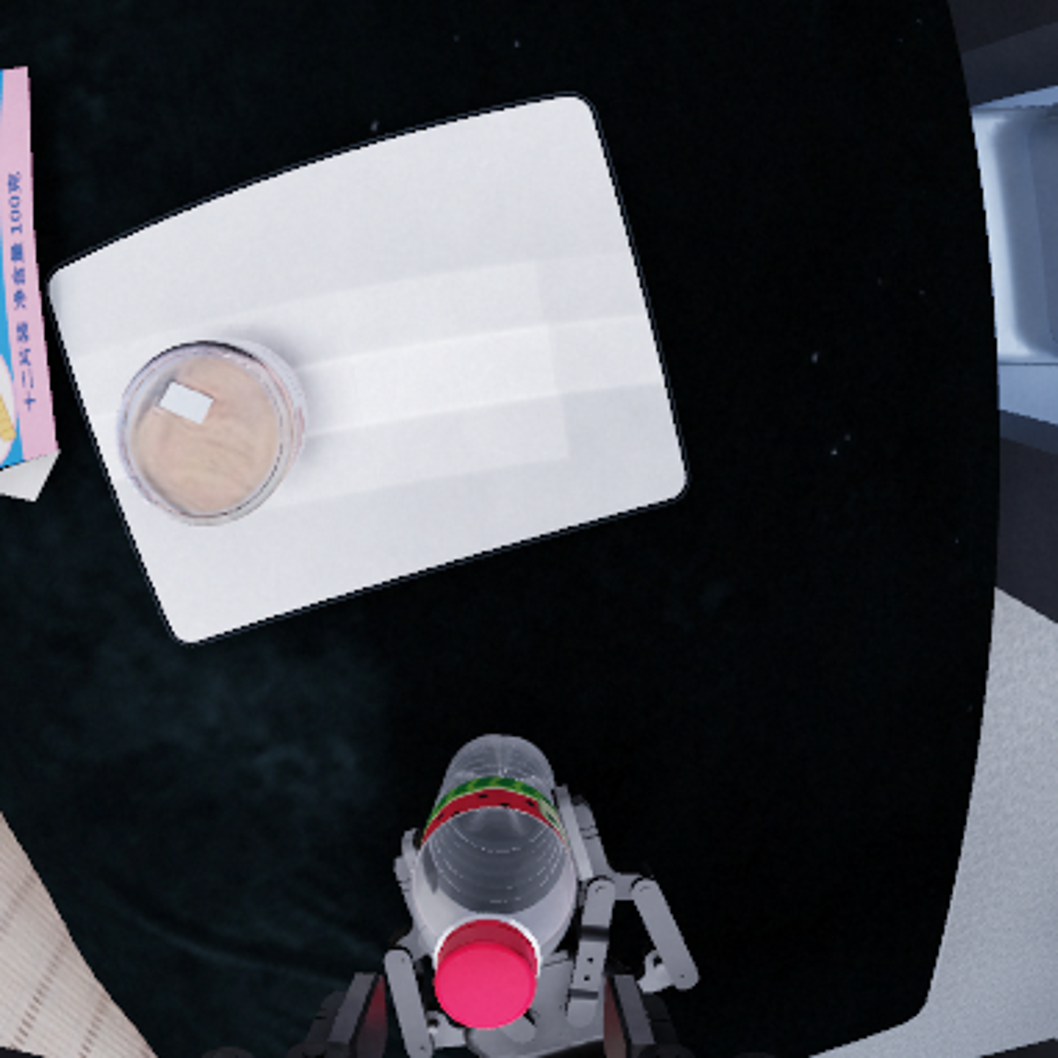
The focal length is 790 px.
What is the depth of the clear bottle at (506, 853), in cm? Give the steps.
Physical span ≈ 5.5 cm
Endpoints: (421, 842), (572, 862)
Span in the image = √((572 − 421)² + (862 − 842)²) = 152 px
Depth = focal length × physical span / span in the image = 790 × 5.5 / 152 = 28.6 cm
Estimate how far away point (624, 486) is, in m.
0.417
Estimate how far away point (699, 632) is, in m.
0.463
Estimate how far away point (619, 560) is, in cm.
44.0
